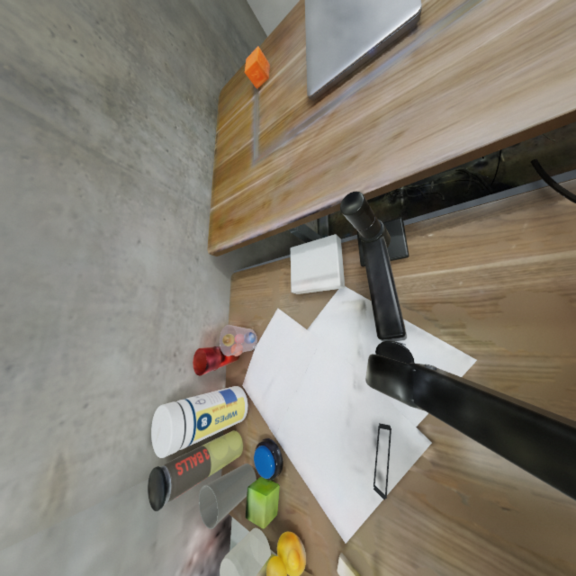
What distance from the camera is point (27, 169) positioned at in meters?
0.398

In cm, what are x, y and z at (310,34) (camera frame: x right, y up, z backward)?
(6.0, 65.9, -52.0)

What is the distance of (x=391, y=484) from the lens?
14.82 inches

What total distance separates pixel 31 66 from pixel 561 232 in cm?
104.0

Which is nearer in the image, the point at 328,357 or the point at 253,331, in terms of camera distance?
the point at 328,357

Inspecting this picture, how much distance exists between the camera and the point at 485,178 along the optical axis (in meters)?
0.955

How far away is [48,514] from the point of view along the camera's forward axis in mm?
366

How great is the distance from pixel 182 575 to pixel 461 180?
1788 mm

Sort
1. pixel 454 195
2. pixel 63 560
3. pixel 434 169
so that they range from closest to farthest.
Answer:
pixel 434 169
pixel 63 560
pixel 454 195

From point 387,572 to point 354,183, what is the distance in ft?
2.383

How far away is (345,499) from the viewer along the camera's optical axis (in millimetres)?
417

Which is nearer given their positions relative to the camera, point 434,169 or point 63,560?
point 434,169

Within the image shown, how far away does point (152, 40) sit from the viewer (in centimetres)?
64.2

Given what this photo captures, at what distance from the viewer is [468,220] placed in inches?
14.79

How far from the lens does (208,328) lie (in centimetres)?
67.0

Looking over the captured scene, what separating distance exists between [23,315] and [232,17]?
1538 mm

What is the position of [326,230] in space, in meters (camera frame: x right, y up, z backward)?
(0.268, 0.400, -1.398)
